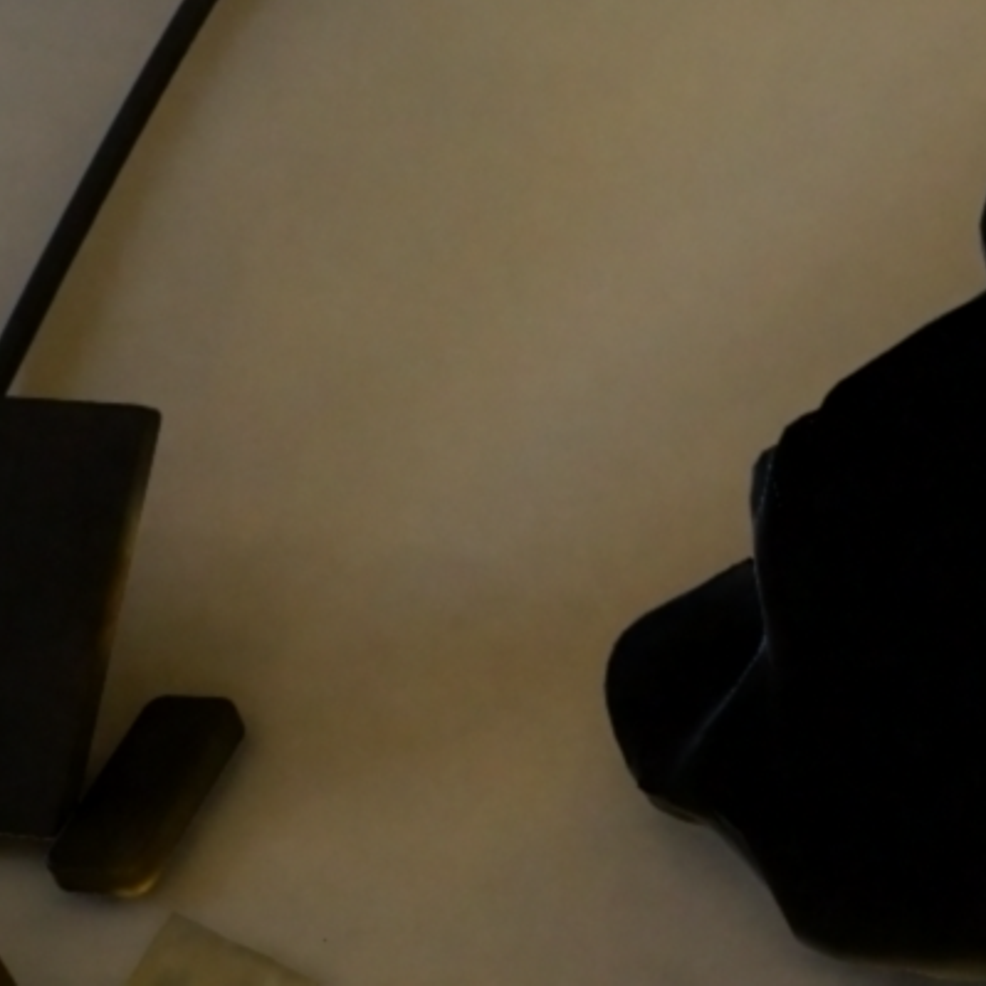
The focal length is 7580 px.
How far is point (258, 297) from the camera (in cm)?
274.8
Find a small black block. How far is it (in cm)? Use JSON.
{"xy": [166, 777], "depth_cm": 253.8}
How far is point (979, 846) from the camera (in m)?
2.310
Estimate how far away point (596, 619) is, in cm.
255.2
